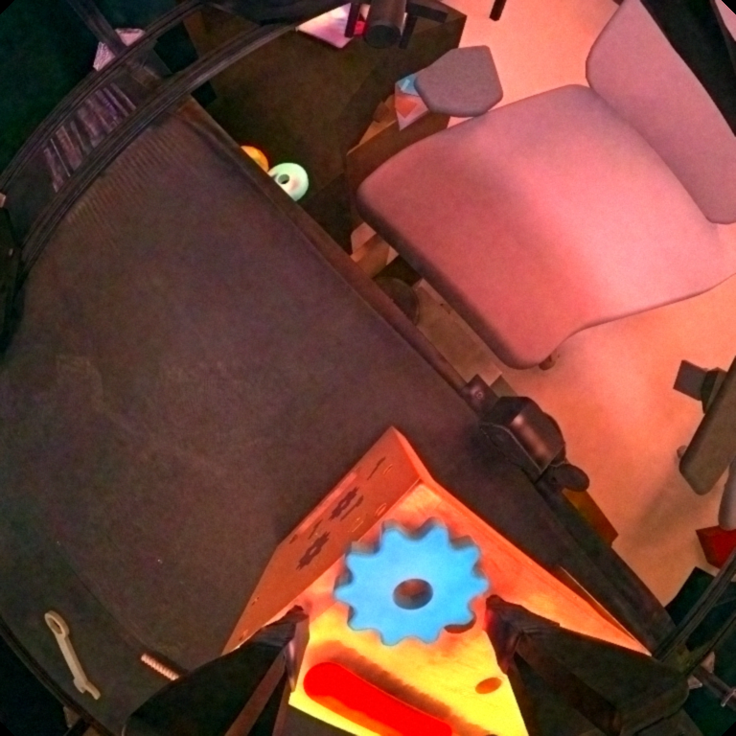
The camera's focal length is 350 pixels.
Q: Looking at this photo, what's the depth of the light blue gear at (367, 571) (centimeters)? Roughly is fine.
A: approximately 10 centimeters
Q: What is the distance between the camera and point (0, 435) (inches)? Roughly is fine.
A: approximately 9 inches
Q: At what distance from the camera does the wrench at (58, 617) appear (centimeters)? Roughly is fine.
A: approximately 23 centimeters
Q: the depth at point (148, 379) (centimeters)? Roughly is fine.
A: approximately 24 centimeters
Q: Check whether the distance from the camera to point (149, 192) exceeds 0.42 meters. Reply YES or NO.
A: NO
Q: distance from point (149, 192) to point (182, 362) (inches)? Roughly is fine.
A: approximately 6 inches
